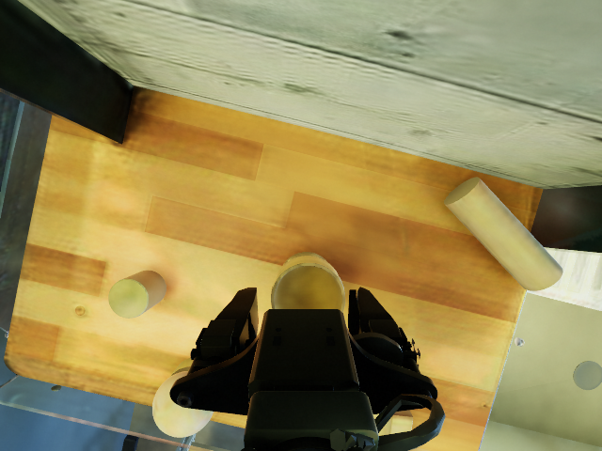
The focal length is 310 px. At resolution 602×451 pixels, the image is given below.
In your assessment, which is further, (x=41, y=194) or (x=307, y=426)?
(x=41, y=194)

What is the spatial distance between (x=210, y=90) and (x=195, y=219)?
0.095m

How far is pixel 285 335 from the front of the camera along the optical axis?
0.095 metres

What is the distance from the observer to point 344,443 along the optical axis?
64 mm

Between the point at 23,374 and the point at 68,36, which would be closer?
the point at 68,36

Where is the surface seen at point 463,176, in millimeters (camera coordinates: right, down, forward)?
(127, -39, 239)

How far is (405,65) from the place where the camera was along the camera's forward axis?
0.372 feet

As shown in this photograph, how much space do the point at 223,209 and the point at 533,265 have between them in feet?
0.751

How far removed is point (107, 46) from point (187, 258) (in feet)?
0.479

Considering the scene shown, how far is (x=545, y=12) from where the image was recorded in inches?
2.93

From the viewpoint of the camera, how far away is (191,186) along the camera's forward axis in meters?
0.239

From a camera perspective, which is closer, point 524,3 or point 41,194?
point 524,3

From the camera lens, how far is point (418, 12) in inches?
3.35

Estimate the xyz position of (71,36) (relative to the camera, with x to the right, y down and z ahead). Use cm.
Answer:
(-12.3, -10.1, 16.4)

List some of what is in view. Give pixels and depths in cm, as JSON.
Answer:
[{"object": "long cylinder", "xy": [533, 270], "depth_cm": 21.6}, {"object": "small cylinder", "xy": [124, 301], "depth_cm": 21.4}]

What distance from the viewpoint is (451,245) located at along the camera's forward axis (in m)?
0.243

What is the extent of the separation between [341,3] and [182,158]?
182mm

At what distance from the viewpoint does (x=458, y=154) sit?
20.7 centimetres
